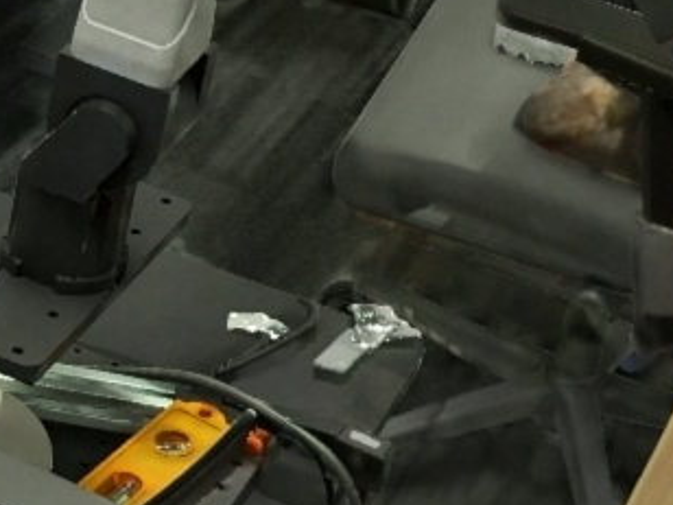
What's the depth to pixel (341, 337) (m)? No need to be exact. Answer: 1.8 m
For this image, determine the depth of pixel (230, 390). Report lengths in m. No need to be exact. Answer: 1.6 m
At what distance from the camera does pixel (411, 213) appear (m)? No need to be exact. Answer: 2.8 m
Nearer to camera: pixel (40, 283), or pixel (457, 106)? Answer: Pixel (40, 283)
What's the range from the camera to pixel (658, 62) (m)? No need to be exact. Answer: 2.6 m
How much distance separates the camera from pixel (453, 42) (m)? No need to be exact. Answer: 3.0 m
